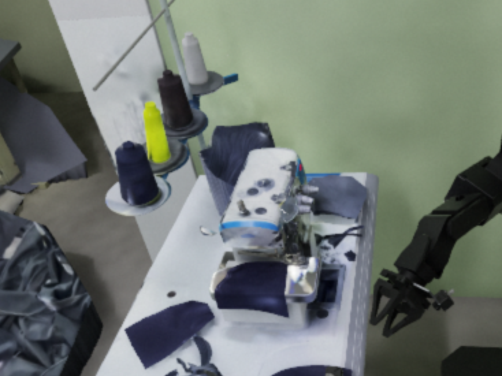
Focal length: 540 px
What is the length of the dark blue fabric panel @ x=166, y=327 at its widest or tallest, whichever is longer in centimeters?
17.7 centimeters
